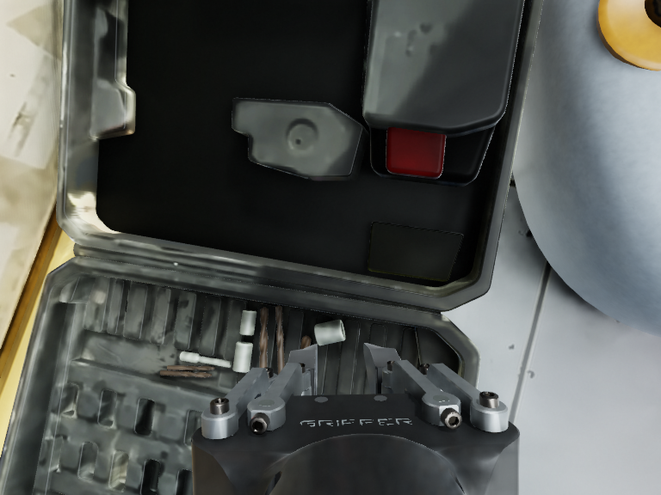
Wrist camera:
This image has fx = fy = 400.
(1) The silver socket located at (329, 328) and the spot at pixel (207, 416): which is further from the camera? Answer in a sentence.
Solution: Between the spot at pixel (207, 416) and the silver socket located at (329, 328), the one that lies farther from the camera is the silver socket located at (329, 328).
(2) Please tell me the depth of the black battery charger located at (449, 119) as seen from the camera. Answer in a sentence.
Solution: In camera coordinates, the black battery charger located at (449, 119) has a depth of 209mm.
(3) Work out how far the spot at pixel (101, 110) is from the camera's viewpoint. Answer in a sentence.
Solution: The spot at pixel (101, 110) has a depth from the camera of 295mm.
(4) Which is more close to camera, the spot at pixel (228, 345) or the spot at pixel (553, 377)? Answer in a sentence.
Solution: Looking at the spot at pixel (228, 345) and the spot at pixel (553, 377), what sits nearer the lens is the spot at pixel (228, 345).
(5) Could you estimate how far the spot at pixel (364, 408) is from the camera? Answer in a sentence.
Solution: In this image, the depth of the spot at pixel (364, 408) is roughly 127mm.
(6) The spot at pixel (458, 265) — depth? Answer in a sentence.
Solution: The camera is separated from the spot at pixel (458, 265) by 258mm.
